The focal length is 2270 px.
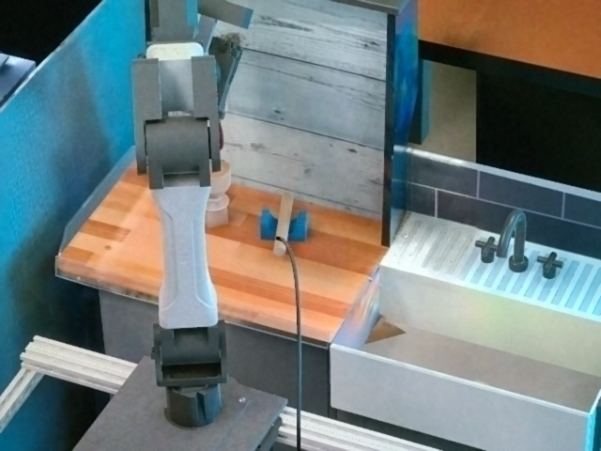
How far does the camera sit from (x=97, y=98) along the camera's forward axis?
3.139 metres

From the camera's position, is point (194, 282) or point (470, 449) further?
point (470, 449)

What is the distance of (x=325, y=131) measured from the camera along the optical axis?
9.708 ft

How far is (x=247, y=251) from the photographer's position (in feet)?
9.748

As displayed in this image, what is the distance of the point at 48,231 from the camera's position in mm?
3071

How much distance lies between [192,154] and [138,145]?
0.059 m

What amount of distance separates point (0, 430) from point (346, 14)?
66.9 cm

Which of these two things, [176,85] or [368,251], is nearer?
[176,85]

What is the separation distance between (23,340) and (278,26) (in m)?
0.561

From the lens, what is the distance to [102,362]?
2727mm

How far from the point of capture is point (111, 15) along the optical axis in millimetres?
3138

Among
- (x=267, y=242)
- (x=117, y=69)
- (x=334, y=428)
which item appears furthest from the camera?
(x=117, y=69)

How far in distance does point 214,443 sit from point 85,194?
2.182ft

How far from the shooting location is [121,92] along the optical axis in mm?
3205

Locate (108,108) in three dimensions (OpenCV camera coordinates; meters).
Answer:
(-0.269, -0.164, 3.175)

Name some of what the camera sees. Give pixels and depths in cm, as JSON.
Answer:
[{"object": "pale wooden stick", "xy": [285, 224], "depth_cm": 297.2}, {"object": "wooden cube", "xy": [223, 217], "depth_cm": 300.5}]

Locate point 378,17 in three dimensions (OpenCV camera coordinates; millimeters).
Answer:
(97, -258, 2811)

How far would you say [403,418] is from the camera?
285.2 cm
